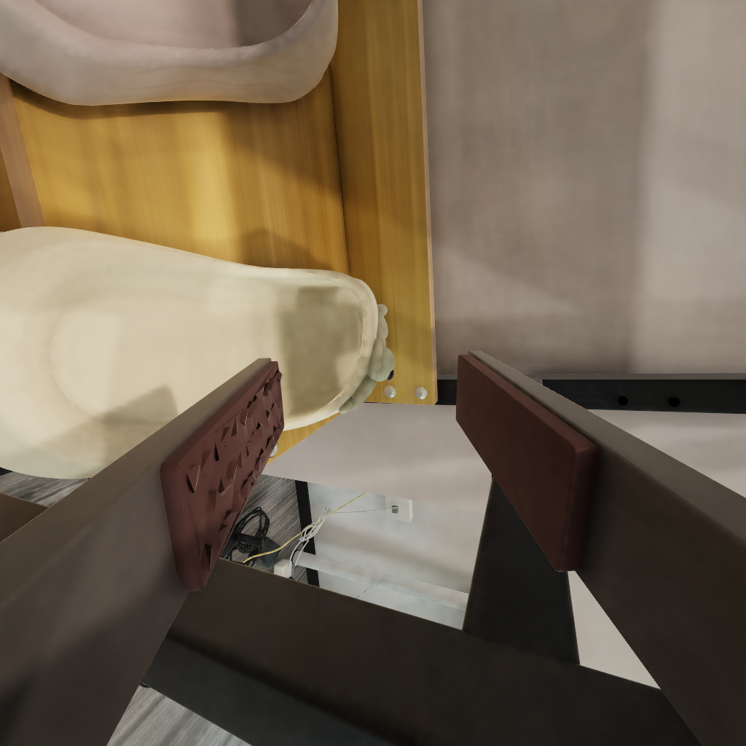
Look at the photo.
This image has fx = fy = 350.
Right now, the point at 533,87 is 334 millimeters from the gripper tips.
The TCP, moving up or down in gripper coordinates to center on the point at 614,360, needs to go 41 millimeters down.
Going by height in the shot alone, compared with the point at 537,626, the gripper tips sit higher.
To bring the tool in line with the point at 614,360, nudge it right.
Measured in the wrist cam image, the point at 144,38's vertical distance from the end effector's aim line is 117 millimeters up.
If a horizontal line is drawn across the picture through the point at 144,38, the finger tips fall below it.
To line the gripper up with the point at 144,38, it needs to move 83 millimeters to the left.
